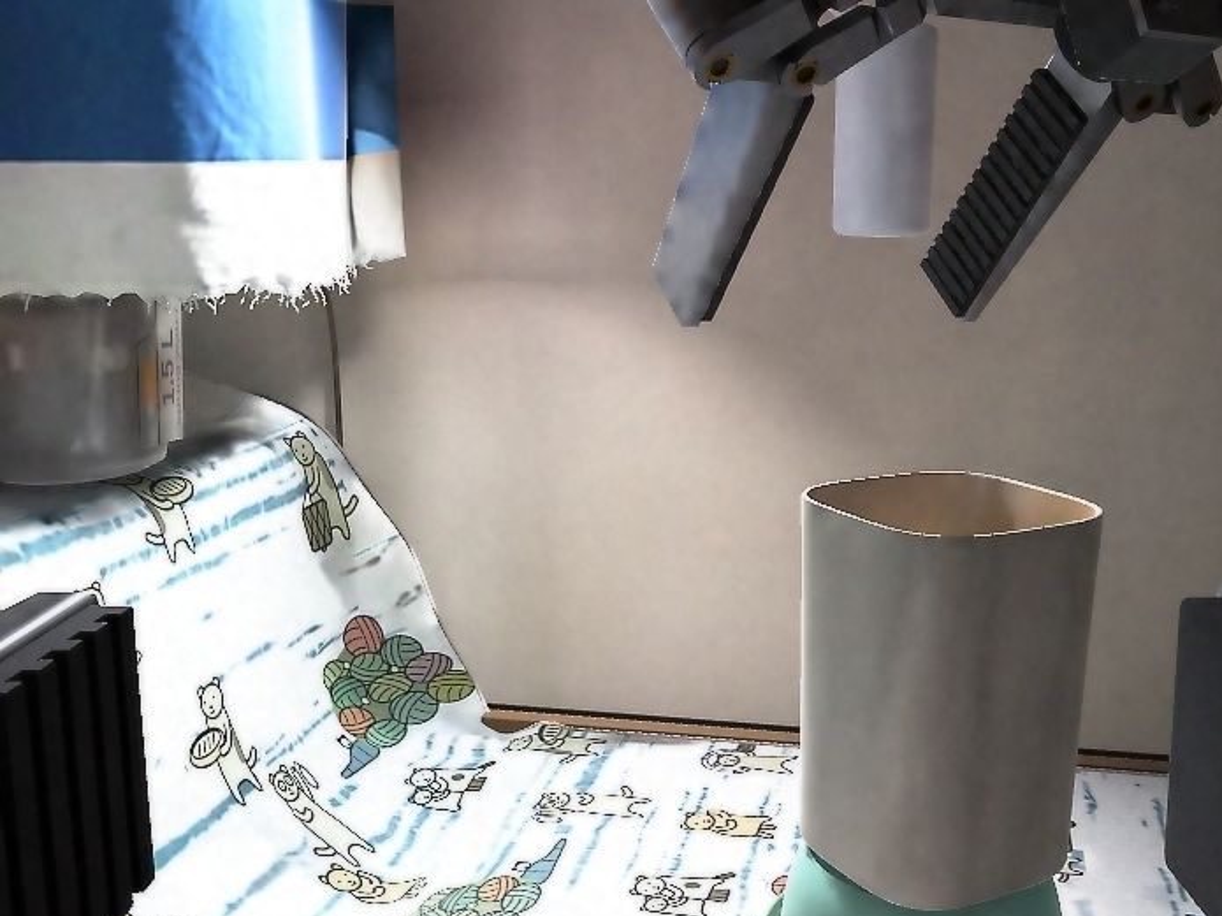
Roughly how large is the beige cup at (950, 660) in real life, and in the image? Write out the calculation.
Actual span ~ 12.8 cm
Opposite edges: (948, 908), (953, 471)
Apparent span = sqrt((953 - 948)**2 + (908 - 471)**2) = 437 px
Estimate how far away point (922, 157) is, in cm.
61.1
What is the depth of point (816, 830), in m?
0.400
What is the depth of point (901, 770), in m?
0.366
